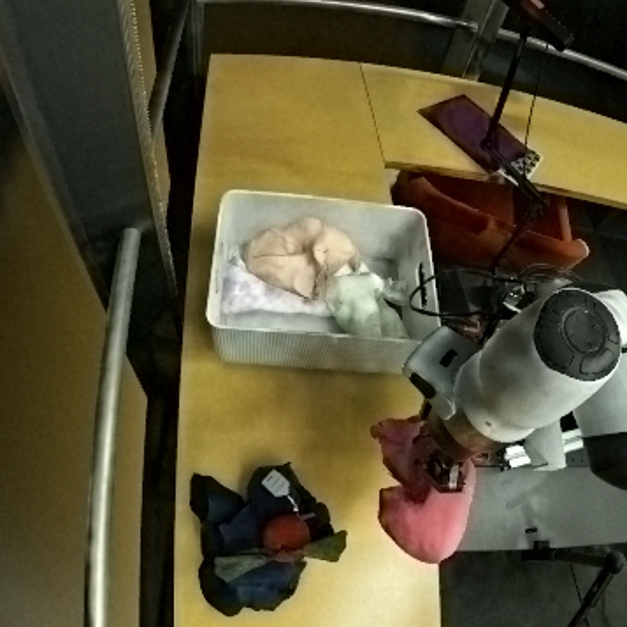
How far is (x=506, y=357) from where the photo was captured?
1.126ft

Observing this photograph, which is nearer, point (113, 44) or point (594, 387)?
point (594, 387)

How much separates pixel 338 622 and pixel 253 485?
0.277 m

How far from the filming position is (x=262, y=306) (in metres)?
0.945

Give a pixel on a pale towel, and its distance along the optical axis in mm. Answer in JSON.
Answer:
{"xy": [353, 290], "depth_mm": 926}

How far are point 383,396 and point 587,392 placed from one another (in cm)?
62.5

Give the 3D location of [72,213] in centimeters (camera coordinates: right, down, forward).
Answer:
(-39.5, -17.5, 75.3)

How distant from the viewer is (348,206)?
937 millimetres

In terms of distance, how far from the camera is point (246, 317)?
3.129ft

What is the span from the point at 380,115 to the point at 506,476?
0.991m

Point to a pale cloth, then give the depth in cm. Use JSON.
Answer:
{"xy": [308, 259], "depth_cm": 95.4}

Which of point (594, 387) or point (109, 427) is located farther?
point (109, 427)

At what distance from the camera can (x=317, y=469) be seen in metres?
0.837

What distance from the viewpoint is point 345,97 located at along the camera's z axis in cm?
134.4

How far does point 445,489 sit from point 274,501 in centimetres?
35.1

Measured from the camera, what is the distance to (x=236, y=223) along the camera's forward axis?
3.208ft

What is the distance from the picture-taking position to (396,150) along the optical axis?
4.132 feet

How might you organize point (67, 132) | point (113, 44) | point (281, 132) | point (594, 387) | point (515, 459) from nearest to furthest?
point (594, 387) → point (113, 44) → point (67, 132) → point (515, 459) → point (281, 132)

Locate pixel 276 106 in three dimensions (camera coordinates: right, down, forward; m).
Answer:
(-0.091, -0.567, 1.283)

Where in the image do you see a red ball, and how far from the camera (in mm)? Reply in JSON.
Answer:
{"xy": [287, 540], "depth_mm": 687}
